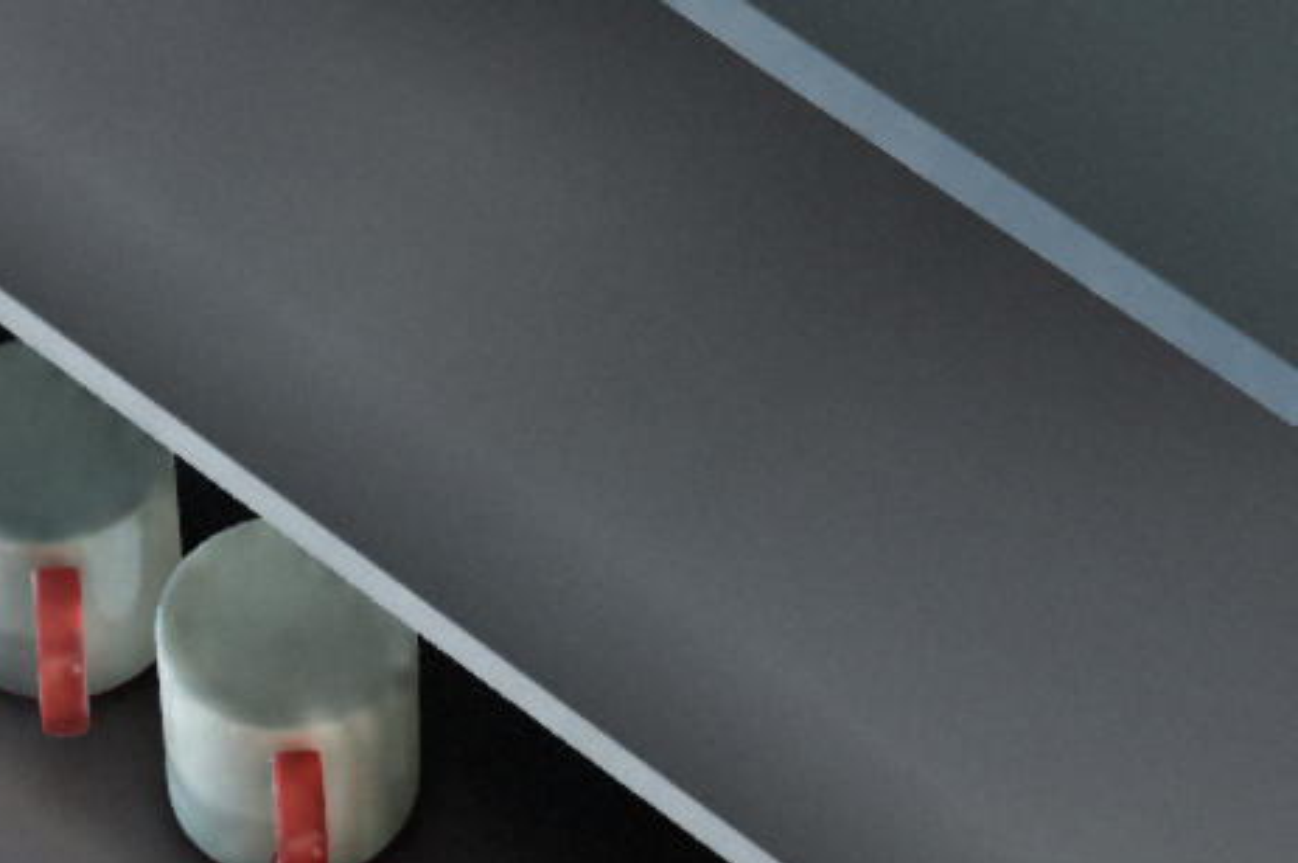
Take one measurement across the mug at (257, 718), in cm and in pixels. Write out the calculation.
Actual size ≈ 8.1 cm
Endpoints: (162, 721), (417, 715)
Apparent size = √((417 − 162)² + (721 − 715)²) = 255 px
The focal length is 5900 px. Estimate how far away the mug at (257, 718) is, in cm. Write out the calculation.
Depth = focal length × actual size ÷ apparent size = 5900 × 8.1 ÷ 255 = 187.4 cm
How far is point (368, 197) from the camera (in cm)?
161.7
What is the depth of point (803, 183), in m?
1.618
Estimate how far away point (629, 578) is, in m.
1.547
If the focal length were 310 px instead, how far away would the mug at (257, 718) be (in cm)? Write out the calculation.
Depth = focal length × actual size ÷ apparent size = 310 × 8.1 ÷ 255 = 9.8 cm
